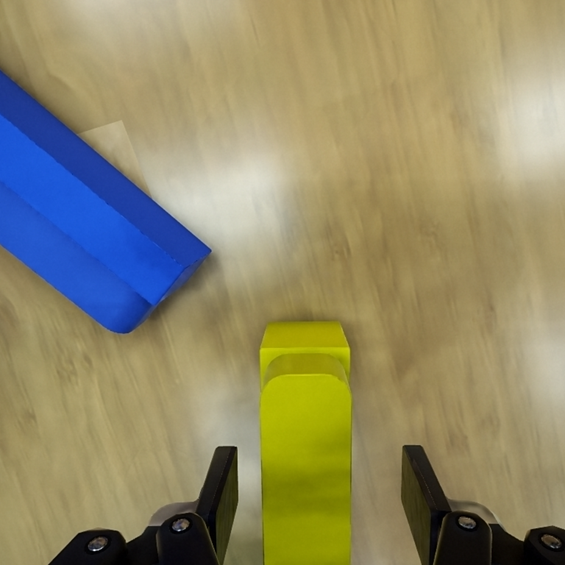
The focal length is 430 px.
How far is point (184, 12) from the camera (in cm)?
16.7
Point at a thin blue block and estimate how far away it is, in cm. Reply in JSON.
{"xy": [68, 242], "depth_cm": 15.1}
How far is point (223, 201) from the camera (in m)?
0.178
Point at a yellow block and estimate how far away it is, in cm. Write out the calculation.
Pixel: (301, 468)
Edges: (260, 443), (351, 443)
Size in pixels = 351 - 260 = 91 px
Real size: about 2.8 cm
Distance = focal length * real size / size in pixels = 430 * 2.8 / 91 = 13.2 cm
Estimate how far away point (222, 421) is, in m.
0.192
